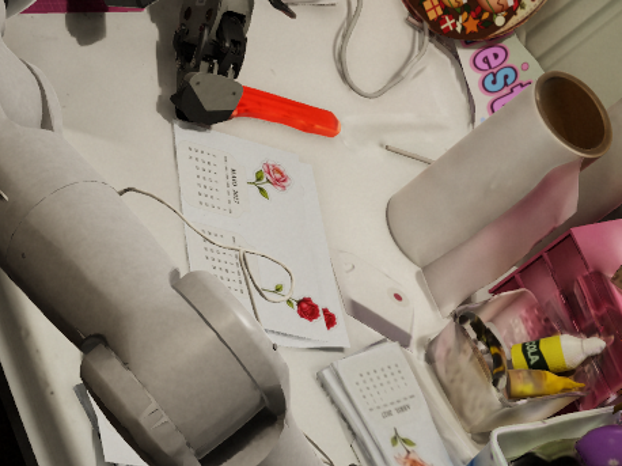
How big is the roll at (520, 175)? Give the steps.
Physical span ≈ 24.1 cm
Opposite edges: (413, 263), (604, 107)
Apparent span = sqrt((604 - 413)^2 + (263 - 107)^2) = 247 px
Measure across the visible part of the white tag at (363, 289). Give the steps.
Physical span ≈ 12.2 cm
Opposite edges: (327, 248), (412, 345)
Apparent span = sqrt((412 - 327)^2 + (345 - 248)^2) = 129 px
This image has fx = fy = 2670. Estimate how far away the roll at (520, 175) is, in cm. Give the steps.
Distance from the camera = focal length * physical span / apparent span = 2670 * 24.1 / 247 = 260.5 cm
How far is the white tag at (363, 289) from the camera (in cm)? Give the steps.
Distance from the camera = focal length * physical span / apparent span = 2670 * 12.2 / 129 = 252.5 cm
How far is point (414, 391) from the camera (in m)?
2.47
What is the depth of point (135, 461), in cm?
223.9
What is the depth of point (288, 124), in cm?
257.2
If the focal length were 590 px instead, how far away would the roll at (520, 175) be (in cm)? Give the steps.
Distance from the camera = focal length * physical span / apparent span = 590 * 24.1 / 247 = 57.6 cm
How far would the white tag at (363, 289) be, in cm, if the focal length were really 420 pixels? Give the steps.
Distance from the camera = focal length * physical span / apparent span = 420 * 12.2 / 129 = 39.7 cm
